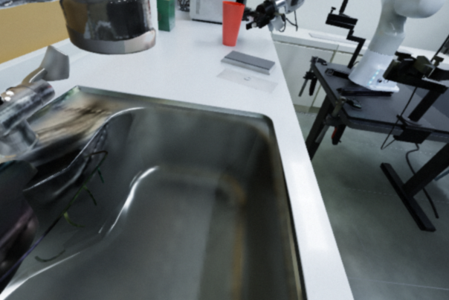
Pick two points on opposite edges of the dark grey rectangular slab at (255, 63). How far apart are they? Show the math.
True size ≈ 17.0 cm
Opposite edges: (226, 55), (274, 69)
Apparent size = √((274 - 226)² + (69 - 55)²) = 50 px
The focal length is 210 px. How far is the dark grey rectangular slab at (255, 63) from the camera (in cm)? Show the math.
Distance = focal length · true size / apparent size = 210 · 17.0 / 50 = 71.4 cm
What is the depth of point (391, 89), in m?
0.934
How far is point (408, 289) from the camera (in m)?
1.036
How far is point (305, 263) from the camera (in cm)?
24.4
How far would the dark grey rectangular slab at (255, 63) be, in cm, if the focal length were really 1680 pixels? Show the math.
Distance = focal length · true size / apparent size = 1680 · 17.0 / 50 = 571.2 cm
